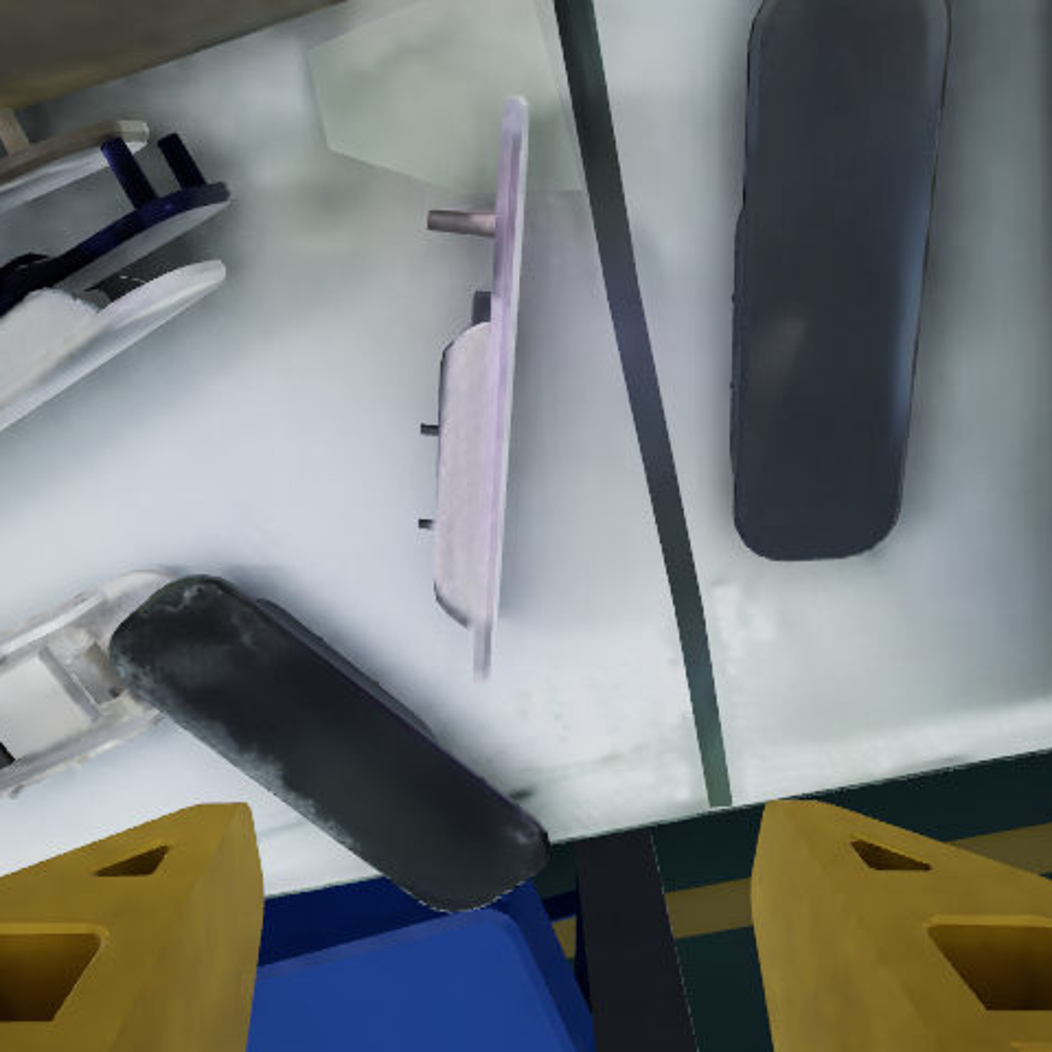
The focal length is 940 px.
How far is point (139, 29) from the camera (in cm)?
13.3
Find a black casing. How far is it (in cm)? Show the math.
Location: (424, 825)
Edges: (143, 602), (523, 881)
Apparent size = √((523 - 143)² + (881 - 602)²) = 471 px
Actual size ≈ 10.0 cm
Distance from the camera = focal length · actual size / apparent size = 940 · 10.0 / 471 = 20.0 cm
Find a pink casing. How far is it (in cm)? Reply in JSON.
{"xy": [470, 595], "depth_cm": 16.2}
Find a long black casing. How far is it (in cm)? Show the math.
Location: (868, 233)
Edges: (734, 272), (924, 284)
Apparent size = √((924 - 734)² + (284 - 272)²) = 190 px
Actual size ≈ 3.1 cm
Distance from the camera = focal length · actual size / apparent size = 940 · 3.1 / 190 = 15.3 cm
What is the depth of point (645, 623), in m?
0.197
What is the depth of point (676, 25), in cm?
15.6
